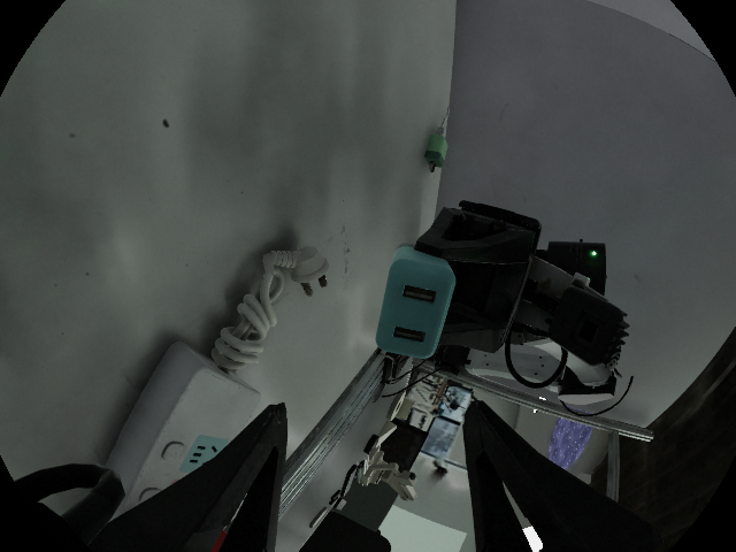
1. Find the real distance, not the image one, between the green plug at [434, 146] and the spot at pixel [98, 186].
~44.2 cm
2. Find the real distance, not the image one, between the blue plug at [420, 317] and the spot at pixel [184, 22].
~18.3 cm
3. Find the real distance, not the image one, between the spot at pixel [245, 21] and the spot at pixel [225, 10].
~1.5 cm
